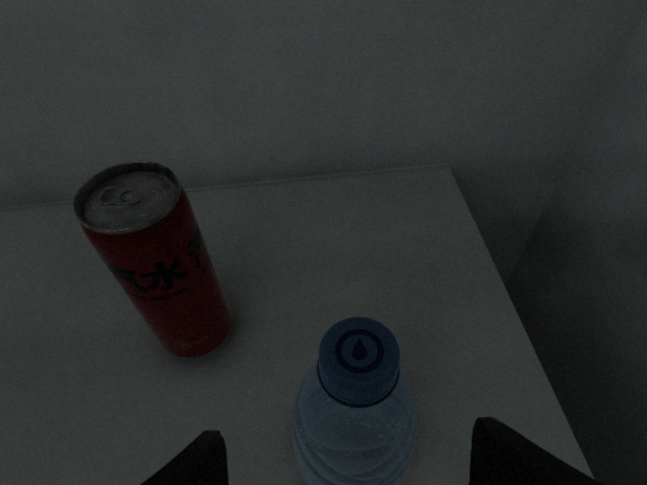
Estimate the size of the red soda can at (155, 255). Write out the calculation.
Real size ≈ 14.5 cm
Endpoints: (111, 166), (205, 354)
Size in the image = sqrt((205 - 111)^2 + (354 - 166)^2) = 210 px
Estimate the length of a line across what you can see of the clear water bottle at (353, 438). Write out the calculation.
Real size ≈ 5.9 cm
Endpoints: (292, 434), (415, 444)
Size in the image = sqrt((415 - 292)^2 + (444 - 434)^2) = 123 px
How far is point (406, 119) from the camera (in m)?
0.424
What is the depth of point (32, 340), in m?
0.346
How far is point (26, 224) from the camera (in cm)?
42.4
